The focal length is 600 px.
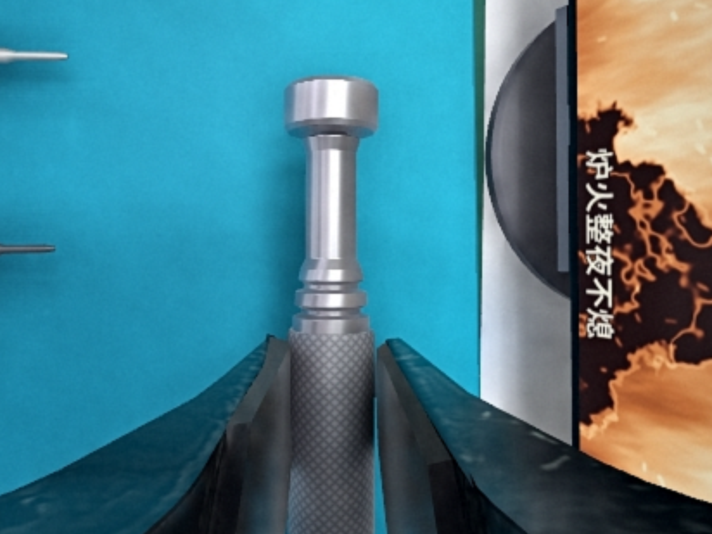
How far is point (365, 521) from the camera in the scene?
0.106 m

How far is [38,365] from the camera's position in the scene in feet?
0.430

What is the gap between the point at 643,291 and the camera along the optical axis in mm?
105

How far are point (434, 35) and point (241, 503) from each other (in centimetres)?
11.7

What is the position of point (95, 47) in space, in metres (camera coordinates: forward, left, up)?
(0.129, 0.057, 0.048)

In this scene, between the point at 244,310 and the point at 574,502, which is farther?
the point at 244,310

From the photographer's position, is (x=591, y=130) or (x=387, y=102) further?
(x=387, y=102)

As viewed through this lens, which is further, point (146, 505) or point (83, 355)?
point (83, 355)

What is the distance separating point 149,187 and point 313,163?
47mm

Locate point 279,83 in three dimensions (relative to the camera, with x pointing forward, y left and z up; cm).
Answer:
(13.5, 1.8, 4.1)

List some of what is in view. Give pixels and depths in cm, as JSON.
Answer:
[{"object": "grey screwdriver", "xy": [320, 356], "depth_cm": 10.3}, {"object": "phone stand", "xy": [540, 218], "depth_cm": 14.1}]

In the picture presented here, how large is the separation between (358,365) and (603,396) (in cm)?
4.6

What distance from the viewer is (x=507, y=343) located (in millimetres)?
148

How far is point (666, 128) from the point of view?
0.101m

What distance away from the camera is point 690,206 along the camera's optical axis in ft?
0.322

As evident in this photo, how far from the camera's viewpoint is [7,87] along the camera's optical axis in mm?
127

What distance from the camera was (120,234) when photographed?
0.132 metres
